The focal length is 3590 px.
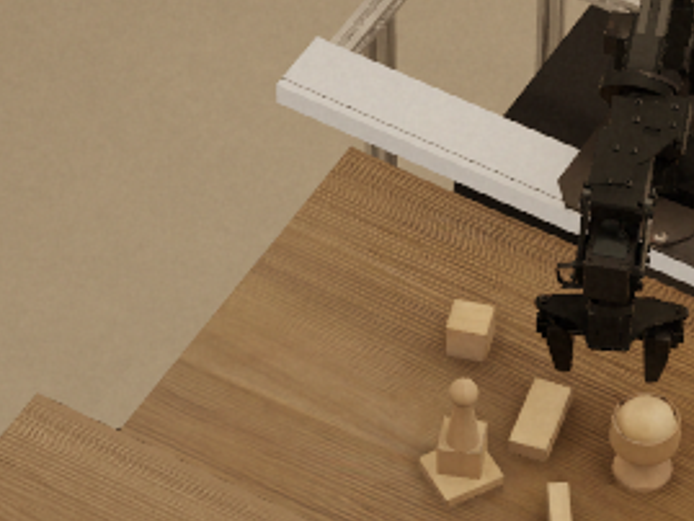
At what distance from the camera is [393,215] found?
2673mm

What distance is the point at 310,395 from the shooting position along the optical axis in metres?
2.561

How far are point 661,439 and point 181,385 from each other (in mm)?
353

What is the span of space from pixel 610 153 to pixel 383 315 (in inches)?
13.53

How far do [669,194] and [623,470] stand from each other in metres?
0.272

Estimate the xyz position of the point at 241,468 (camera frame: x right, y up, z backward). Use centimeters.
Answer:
(-7.4, -14.6, -251.9)

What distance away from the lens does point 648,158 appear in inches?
91.06

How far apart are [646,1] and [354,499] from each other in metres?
0.414

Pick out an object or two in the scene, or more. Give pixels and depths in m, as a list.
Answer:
- wooden cube [475,341]: 2.564 m
- rectangular wooden block [555,403]: 2.535 m
- wooden goblet [628,468]: 2.502 m
- wooden ball [638,416]: 2.457 m
- flat square wooden block [470,488]: 2.493 m

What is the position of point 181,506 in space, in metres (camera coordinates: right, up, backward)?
(-0.107, -0.160, -2.331)

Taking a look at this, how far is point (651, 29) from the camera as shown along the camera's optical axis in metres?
2.347

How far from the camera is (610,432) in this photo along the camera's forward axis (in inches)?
97.76

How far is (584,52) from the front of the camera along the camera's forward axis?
312.6 cm

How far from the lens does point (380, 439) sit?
8.314 feet

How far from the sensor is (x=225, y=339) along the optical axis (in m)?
2.597
